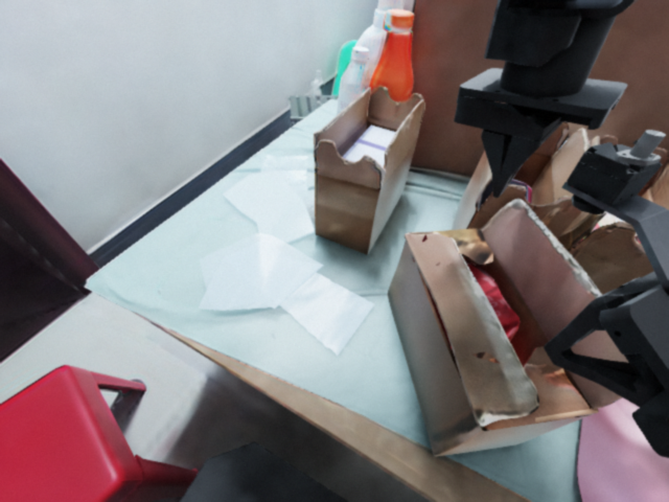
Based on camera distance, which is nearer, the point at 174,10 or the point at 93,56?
the point at 93,56

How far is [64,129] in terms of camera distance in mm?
801

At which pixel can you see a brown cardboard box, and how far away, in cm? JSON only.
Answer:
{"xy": [360, 183], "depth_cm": 41.9}

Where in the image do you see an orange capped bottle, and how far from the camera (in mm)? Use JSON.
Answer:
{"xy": [393, 56], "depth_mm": 506}

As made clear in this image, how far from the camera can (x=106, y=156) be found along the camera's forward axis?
0.923 meters

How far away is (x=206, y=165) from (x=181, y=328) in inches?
42.77

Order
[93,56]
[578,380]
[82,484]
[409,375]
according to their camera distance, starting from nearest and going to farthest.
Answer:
[578,380], [409,375], [82,484], [93,56]

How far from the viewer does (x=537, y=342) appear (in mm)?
293

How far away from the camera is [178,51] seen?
1004 mm

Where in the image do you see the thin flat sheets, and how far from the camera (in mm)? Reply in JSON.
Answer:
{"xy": [273, 278], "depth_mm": 438}

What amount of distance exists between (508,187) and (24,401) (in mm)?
894

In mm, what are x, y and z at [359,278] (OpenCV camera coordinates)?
(41, 46, 486)

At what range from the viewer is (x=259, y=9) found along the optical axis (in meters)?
1.252

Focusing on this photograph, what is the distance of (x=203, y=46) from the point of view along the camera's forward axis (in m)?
1.080

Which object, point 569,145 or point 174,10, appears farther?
point 174,10

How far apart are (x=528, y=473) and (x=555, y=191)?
369 mm

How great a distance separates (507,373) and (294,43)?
5.894 ft

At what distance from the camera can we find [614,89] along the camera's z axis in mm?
211

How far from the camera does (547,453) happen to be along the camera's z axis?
1.115ft

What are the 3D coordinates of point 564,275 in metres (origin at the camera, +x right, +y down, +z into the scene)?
(0.221, 0.024, 0.280)
